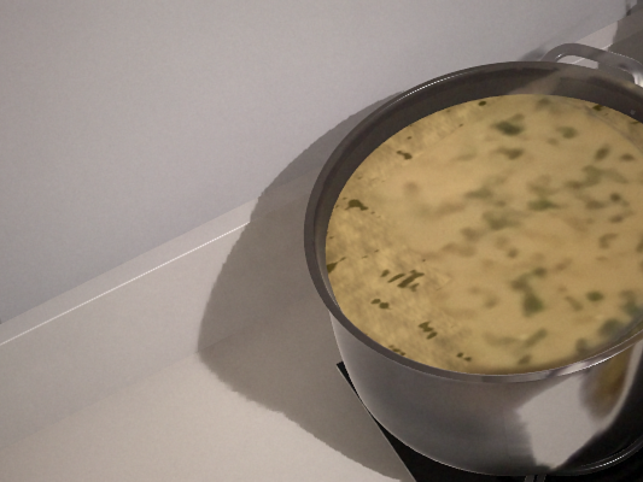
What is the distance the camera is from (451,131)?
132.3cm

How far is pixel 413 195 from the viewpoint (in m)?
1.293

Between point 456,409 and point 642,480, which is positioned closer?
point 456,409

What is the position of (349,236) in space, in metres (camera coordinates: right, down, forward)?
(0.017, -0.003, 1.279)

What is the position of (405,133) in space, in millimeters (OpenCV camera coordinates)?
(53, -68, 1328)

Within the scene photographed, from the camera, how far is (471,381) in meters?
1.174

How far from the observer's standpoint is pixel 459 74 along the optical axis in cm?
132.5

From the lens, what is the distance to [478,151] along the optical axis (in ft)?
4.295

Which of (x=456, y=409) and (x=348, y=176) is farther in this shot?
(x=348, y=176)

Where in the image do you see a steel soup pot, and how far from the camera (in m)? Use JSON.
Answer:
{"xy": [541, 231], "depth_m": 1.261}

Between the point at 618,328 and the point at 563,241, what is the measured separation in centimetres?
7.3

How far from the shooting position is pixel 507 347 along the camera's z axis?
120.9 cm

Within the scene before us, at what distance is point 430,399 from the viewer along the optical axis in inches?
47.80

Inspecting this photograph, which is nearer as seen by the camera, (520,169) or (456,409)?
(456,409)

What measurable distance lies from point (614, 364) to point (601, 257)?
0.264ft

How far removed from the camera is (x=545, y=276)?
123.8 cm

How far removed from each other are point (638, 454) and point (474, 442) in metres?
0.146

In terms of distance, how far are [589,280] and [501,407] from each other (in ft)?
0.313
